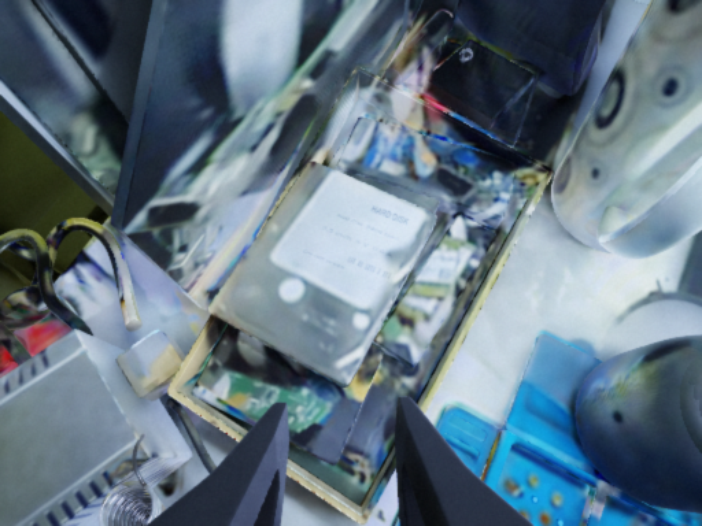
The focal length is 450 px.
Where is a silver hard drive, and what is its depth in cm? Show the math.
Pixel: (325, 321)
Edges: (276, 350), (367, 184)
Size in pixels = √((367 - 276)² + (350 - 184)²) = 189 px
True size ≈ 8.7 cm
Distance = focal length · true size / size in pixels = 450 · 8.7 / 189 = 20.7 cm
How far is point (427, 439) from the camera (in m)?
0.084
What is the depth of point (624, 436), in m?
0.168
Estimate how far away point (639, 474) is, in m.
0.168
